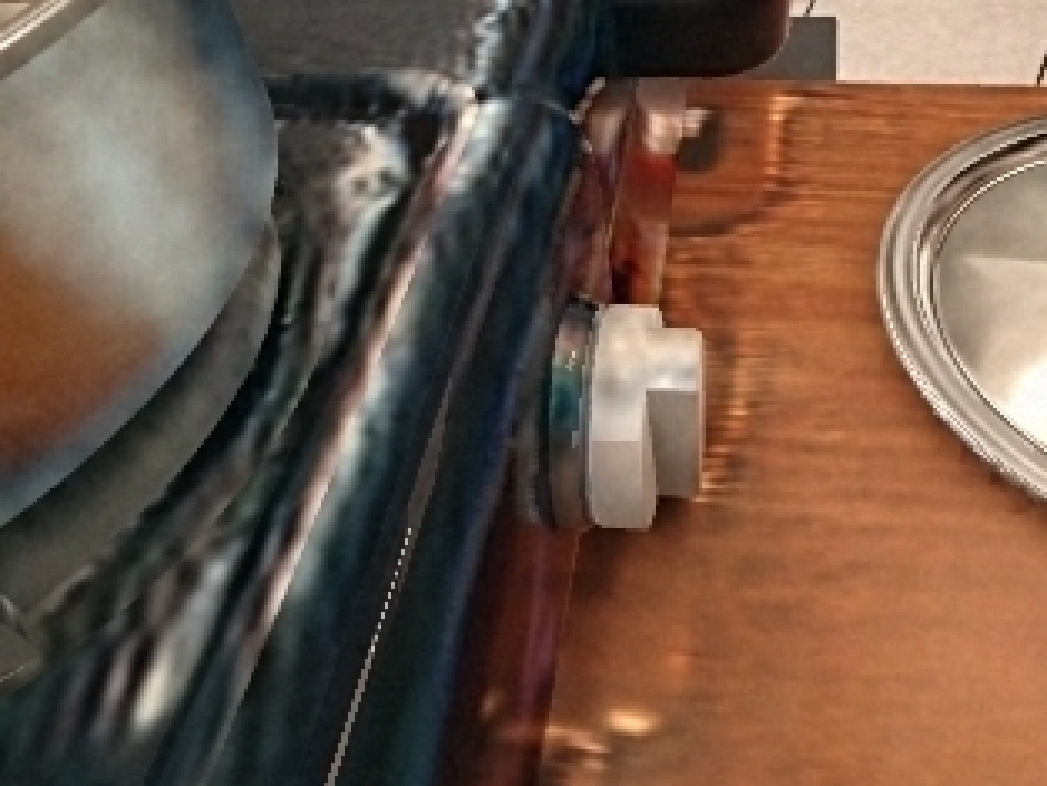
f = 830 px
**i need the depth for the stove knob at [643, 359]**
92 mm

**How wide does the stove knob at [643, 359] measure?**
13 mm

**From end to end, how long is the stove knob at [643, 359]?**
26 mm

